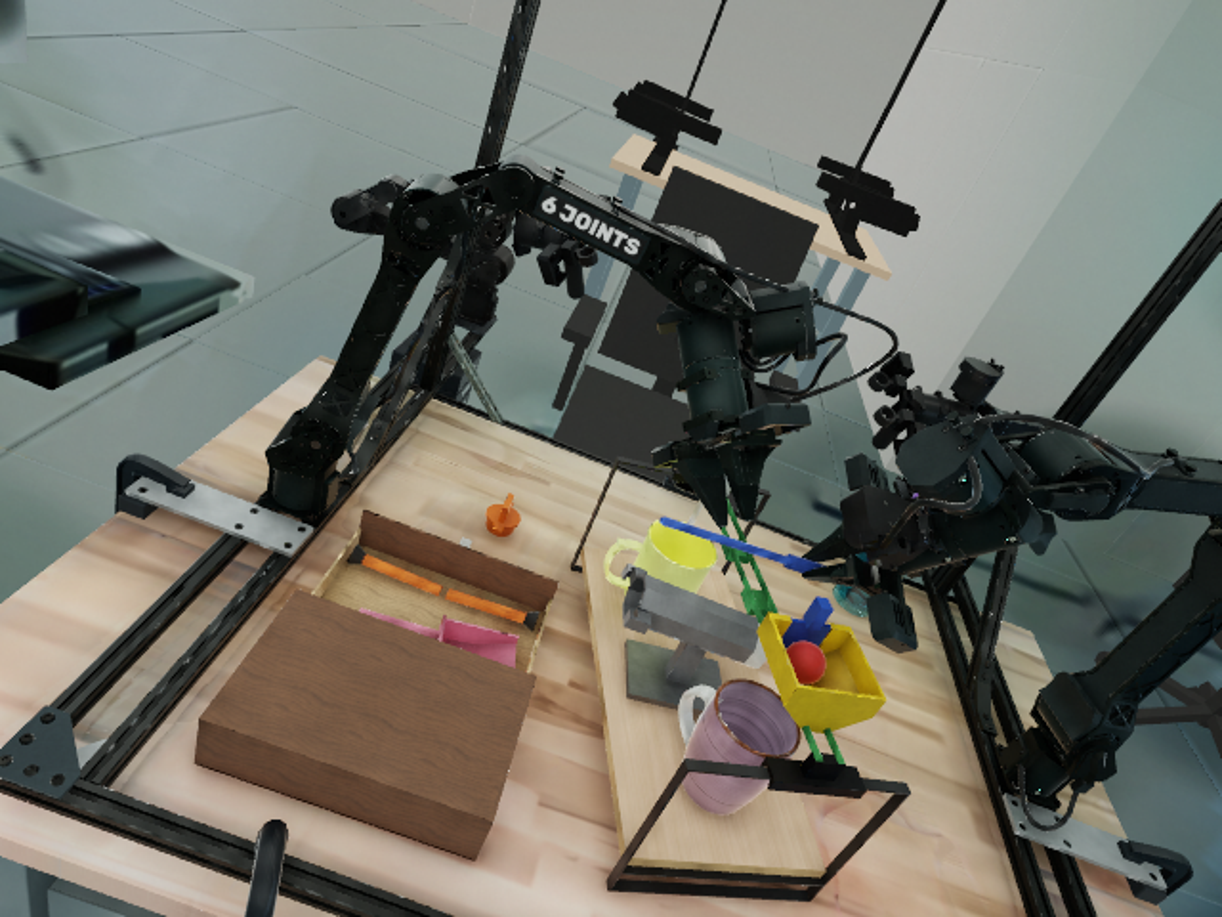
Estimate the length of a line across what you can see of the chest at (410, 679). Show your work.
Actual size ≈ 24.5 cm
Edges: (265, 628), (524, 719)
Size in the image = √((524 − 265)² + (719 − 628)²) = 275 px
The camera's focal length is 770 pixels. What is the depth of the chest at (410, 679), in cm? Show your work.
Depth = focal length × actual size ÷ size in the image = 770 × 24.5 ÷ 275 = 68.6 cm
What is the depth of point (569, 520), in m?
1.075
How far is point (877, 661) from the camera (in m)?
1.055
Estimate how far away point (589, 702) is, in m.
0.827
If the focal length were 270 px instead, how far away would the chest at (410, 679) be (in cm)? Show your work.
Depth = focal length × actual size ÷ size in the image = 270 × 24.5 ÷ 275 = 24.1 cm
